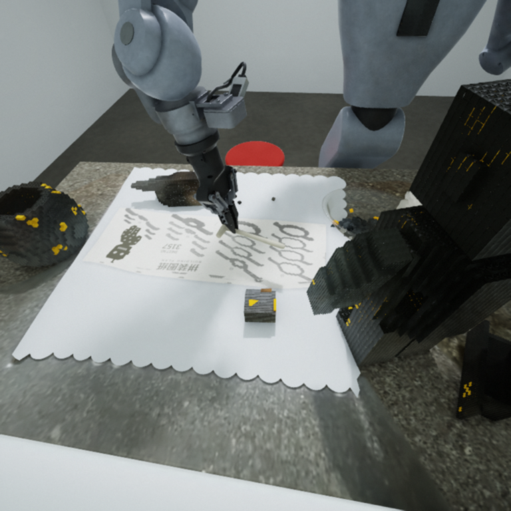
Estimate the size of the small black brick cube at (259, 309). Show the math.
Actual size ≈ 5.9 cm
Opposite edges: (259, 289), (259, 322)
Size in pixels = 322 - 289 = 33 px
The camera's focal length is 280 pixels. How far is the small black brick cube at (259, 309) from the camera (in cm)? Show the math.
Depth = focal length × actual size / size in pixels = 280 × 5.9 / 33 = 50.1 cm
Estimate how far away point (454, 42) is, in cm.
58.9
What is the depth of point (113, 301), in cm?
54.8
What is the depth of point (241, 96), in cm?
36.3
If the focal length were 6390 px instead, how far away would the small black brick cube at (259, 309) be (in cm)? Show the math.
Depth = focal length × actual size / size in pixels = 6390 × 5.9 / 33 = 1142.5 cm
